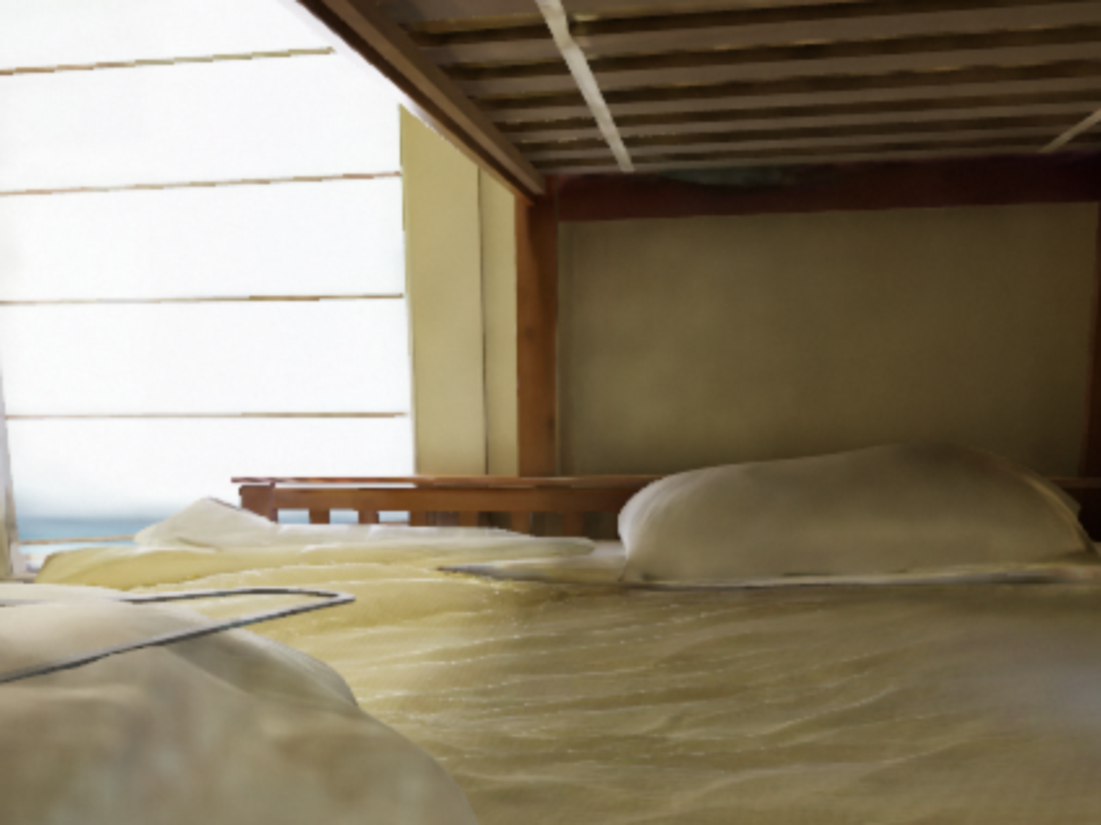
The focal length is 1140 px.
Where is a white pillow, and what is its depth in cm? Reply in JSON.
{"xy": [741, 540], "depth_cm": 165.2}
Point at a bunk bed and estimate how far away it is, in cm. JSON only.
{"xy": [1052, 128], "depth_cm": 161.5}
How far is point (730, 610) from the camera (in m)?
1.508
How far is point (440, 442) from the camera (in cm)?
224.0
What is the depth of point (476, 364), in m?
2.200
